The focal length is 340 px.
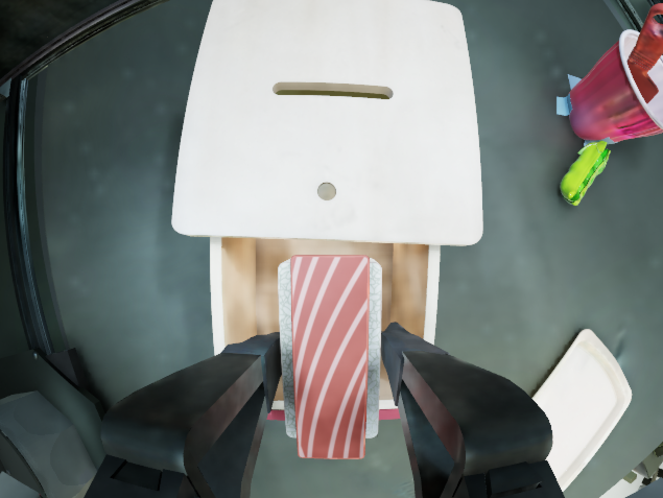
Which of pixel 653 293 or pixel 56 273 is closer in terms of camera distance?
pixel 56 273

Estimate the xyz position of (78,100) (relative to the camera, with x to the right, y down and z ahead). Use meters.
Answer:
(-0.264, -0.153, 0.258)

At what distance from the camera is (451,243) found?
5.96 inches

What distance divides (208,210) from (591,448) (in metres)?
0.432

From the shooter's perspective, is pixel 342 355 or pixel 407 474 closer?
pixel 342 355

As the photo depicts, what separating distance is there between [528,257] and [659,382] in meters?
0.303

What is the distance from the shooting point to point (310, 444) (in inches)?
4.15

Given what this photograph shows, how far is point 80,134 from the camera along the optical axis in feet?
0.842

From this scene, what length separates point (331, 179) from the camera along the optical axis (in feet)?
0.495

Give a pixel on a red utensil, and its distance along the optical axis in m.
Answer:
(644, 50), 0.137 m

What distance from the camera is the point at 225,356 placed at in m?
0.099

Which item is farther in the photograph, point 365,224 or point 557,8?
point 557,8

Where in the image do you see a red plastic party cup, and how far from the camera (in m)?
[601,100], 0.210 m

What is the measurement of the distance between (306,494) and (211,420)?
0.849 feet

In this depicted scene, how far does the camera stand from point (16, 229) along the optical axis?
232 millimetres

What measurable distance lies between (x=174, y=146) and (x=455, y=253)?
0.253 meters

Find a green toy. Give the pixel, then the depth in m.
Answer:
[598, 166], 0.241 m

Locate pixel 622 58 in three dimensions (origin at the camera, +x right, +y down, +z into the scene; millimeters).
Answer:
(230, -153, 165)

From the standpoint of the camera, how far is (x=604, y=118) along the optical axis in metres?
0.220

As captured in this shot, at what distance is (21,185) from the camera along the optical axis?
247 millimetres
